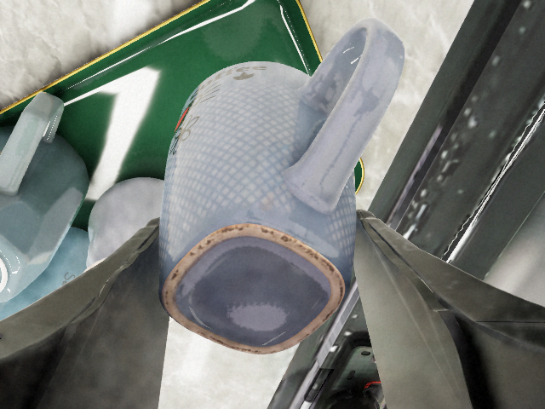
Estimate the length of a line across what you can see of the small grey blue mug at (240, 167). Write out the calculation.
Real size ≈ 6.1 cm
Edge pixels: (168, 150), (355, 196)
Apparent size = √((355 − 168)² + (196 − 150)²) = 193 px
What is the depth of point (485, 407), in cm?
6.6
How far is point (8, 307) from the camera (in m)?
0.28
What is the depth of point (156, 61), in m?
0.30
